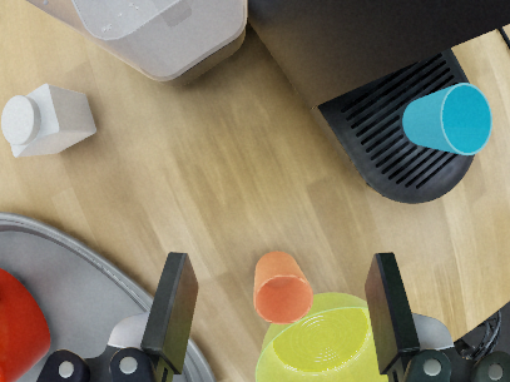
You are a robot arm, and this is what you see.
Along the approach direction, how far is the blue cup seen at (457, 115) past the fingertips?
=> Around 9.9 cm forward.
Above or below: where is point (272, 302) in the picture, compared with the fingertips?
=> In the picture, point (272, 302) is below the fingertips.
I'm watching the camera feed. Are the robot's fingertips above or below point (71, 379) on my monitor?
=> The robot's fingertips appear above point (71, 379) in the picture.
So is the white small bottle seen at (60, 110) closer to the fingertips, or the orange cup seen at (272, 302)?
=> Looks like the orange cup.
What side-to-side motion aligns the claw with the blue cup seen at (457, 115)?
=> Looks like 11.9 cm to the right.
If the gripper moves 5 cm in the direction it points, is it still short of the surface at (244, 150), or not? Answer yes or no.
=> yes
